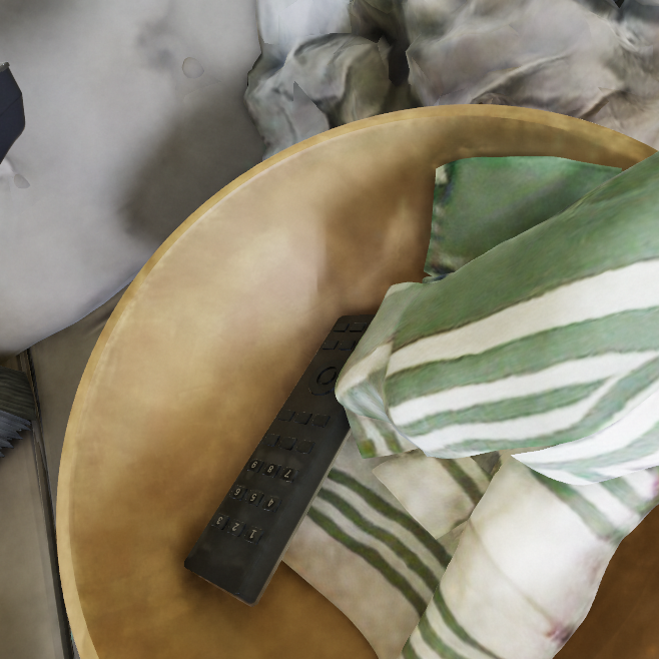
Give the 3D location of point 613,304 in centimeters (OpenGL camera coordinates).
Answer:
(7.8, 0.7, -15.0)

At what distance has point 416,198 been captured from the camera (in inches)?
11.16

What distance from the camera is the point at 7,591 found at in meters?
0.375

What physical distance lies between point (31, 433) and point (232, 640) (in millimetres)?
298

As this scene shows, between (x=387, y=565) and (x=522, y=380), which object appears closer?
(x=522, y=380)

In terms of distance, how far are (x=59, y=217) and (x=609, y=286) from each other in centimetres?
40.9

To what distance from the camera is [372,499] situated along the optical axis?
0.285 meters

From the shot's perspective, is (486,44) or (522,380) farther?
(486,44)

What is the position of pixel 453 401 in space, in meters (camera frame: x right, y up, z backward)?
(0.039, -0.023, -0.173)

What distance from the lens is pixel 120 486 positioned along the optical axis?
0.827 ft

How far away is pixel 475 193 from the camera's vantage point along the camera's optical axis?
0.847 ft

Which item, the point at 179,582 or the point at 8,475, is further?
the point at 8,475

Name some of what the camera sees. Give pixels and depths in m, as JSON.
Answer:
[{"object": "remote", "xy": [255, 521], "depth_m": 0.240}]

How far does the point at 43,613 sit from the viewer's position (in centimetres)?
36.2

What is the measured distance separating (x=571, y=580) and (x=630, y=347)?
0.256 ft

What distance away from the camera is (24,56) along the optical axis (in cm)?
37.2

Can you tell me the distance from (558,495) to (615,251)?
7.5 cm

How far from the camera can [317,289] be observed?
32.0 cm
